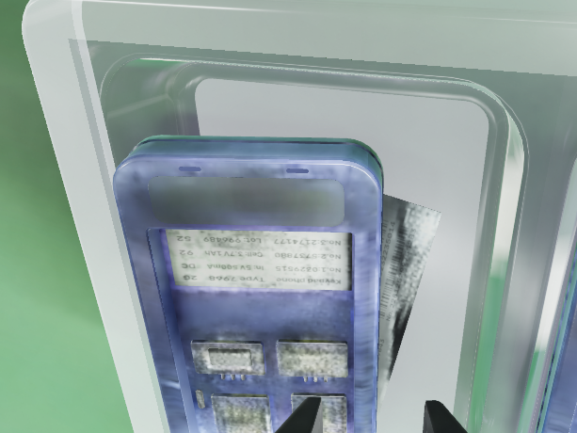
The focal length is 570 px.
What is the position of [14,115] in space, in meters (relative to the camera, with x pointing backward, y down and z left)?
(-0.164, -0.026, 0.071)

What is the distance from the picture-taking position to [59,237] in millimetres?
178

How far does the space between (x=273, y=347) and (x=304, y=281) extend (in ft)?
0.070

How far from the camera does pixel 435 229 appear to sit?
125 millimetres

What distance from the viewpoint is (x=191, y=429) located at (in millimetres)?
151

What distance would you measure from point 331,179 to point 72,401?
0.155 m

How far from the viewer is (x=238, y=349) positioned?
5.54 inches

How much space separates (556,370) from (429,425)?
0.117 ft

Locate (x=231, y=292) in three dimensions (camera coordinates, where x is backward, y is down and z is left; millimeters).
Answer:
(-135, 18, 13)

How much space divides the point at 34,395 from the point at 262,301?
0.443 feet

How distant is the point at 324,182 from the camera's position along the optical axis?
11.3 centimetres

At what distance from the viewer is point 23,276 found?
19.4cm

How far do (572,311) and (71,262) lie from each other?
0.142 meters

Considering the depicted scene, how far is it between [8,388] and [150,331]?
4.92 inches

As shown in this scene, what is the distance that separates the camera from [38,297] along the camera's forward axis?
0.642ft

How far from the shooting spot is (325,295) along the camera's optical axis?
13.2 cm

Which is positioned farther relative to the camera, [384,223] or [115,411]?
[115,411]

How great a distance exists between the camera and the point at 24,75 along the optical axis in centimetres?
15.6

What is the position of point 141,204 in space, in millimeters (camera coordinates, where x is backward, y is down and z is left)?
(-121, -2, 29)

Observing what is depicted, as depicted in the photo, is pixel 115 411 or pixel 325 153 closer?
pixel 325 153
